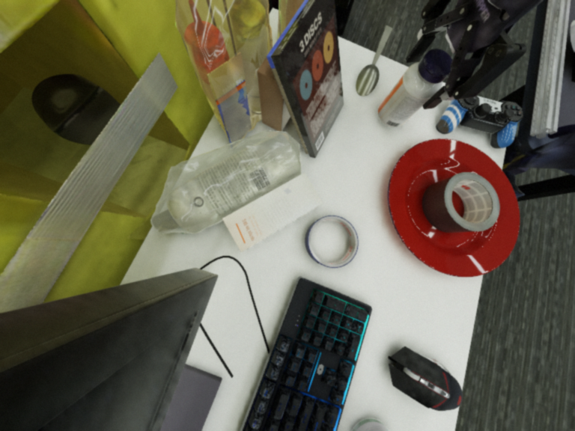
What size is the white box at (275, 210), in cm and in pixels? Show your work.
Real size ≈ 13.9 cm
Edge pixels: (231, 235), (314, 189)
Apparent size = √((314 − 231)² + (235 − 189)²) = 95 px
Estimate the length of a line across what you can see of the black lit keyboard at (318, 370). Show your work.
Real size ≈ 13.2 cm
Edge pixels: (269, 352), (350, 383)
Apparent size = √((350 − 269)² + (383 − 352)²) = 87 px
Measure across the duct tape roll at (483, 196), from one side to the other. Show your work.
Real size ≈ 10.3 cm
Edge pixels: (459, 173), (462, 232)
Apparent size = √((462 − 459)² + (232 − 173)²) = 59 px
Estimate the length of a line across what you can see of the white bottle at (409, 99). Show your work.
Real size ≈ 6.0 cm
Edge pixels: (395, 85), (419, 109)
Apparent size = √((419 − 395)² + (109 − 85)²) = 34 px
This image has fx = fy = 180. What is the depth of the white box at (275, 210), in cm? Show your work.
Distance = focal length × real size / apparent size = 180 × 13.9 / 95 = 26.3 cm
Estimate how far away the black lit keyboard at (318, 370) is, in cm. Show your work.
Distance = focal length × real size / apparent size = 180 × 13.2 / 87 = 27.3 cm
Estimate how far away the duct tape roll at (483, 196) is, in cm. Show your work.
Distance = focal length × real size / apparent size = 180 × 10.3 / 59 = 31.4 cm
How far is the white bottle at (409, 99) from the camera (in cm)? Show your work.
Distance = focal length × real size / apparent size = 180 × 6.0 / 34 = 31.8 cm
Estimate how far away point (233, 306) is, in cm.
28.7
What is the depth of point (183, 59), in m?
0.26
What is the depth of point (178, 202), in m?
0.24
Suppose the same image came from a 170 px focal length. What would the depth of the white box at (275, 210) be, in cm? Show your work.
Distance = focal length × real size / apparent size = 170 × 13.9 / 95 = 24.9 cm
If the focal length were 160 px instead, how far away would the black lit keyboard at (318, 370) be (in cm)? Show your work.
Distance = focal length × real size / apparent size = 160 × 13.2 / 87 = 24.3 cm
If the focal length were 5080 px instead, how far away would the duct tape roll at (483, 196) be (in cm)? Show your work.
Distance = focal length × real size / apparent size = 5080 × 10.3 / 59 = 886.8 cm
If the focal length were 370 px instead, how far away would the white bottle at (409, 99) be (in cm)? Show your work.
Distance = focal length × real size / apparent size = 370 × 6.0 / 34 = 65.3 cm
